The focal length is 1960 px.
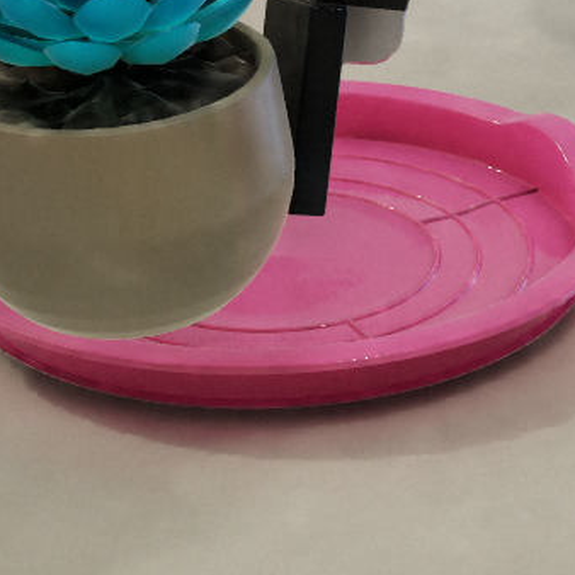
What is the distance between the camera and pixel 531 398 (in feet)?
1.418

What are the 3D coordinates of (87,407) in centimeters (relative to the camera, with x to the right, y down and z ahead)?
(-4.4, 2.7, 43.6)

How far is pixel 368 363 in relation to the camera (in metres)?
0.415

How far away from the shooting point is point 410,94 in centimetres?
55.6

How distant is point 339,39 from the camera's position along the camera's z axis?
34.3 centimetres

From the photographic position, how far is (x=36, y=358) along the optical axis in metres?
0.448

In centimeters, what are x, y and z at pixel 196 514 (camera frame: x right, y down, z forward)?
(-1.8, 4.6, 39.5)

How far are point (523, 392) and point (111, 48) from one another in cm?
16.0

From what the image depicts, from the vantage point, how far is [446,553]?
37.9 centimetres

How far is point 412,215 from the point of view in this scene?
519 millimetres

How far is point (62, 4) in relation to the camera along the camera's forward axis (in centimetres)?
31.9

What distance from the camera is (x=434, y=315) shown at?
0.465m

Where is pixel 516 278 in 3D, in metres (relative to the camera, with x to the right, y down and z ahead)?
(0.056, -0.002, 0.479)
